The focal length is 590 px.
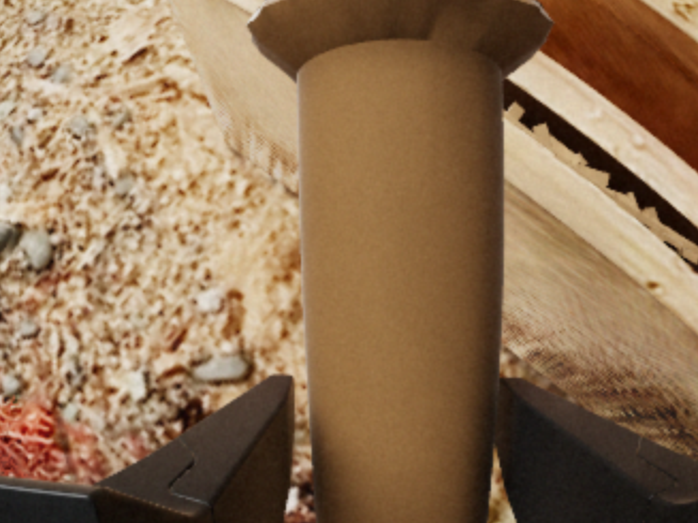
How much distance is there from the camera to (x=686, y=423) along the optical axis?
20.8cm

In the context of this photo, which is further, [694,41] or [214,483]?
[694,41]

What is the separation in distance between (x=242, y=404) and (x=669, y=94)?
19.4 centimetres

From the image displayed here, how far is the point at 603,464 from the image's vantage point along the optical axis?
66 mm

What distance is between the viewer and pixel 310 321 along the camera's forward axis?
0.303 feet

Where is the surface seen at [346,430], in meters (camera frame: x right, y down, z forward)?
(0.000, 0.025, 0.086)

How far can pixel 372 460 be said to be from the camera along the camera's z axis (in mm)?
84

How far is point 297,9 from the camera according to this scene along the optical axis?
0.085 metres

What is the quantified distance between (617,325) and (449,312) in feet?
0.408

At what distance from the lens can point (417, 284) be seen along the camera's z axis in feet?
0.272

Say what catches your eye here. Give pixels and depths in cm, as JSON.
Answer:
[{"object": "wide chisel", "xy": [406, 340], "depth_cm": 8.3}]

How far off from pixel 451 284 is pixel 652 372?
149 mm

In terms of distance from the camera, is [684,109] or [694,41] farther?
[684,109]

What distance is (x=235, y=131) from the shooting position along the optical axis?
286 mm

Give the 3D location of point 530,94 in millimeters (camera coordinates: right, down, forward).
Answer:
(52, -49, 163)

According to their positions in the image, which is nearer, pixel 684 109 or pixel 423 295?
pixel 423 295

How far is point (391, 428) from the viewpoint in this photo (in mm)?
83
